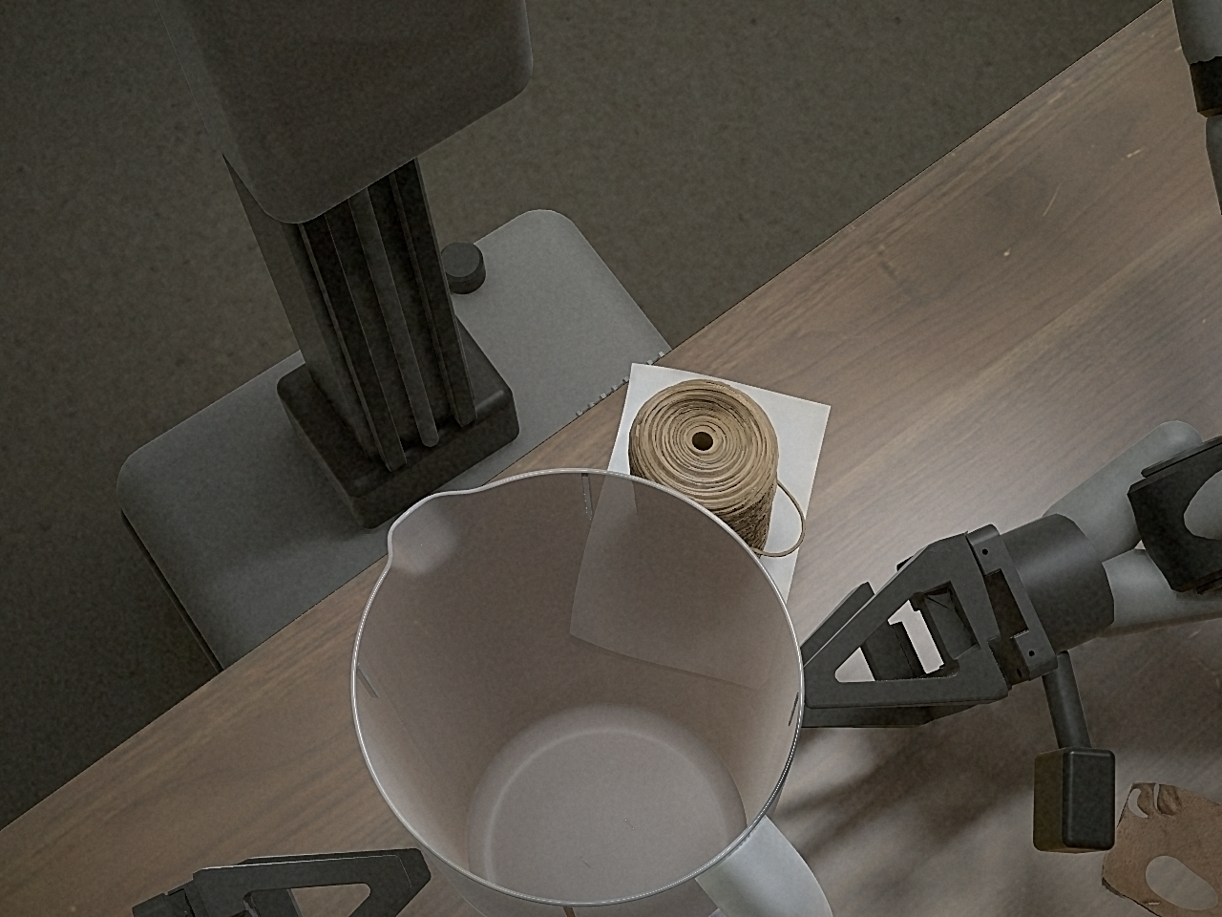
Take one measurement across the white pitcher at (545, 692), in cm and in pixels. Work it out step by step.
Real size ~ 16.7 cm
Endpoints: (350, 692), (804, 692)
Size in the image = 804 - 350 = 454 px
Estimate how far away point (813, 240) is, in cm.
211.5
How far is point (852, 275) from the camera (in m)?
1.122
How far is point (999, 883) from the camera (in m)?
0.996
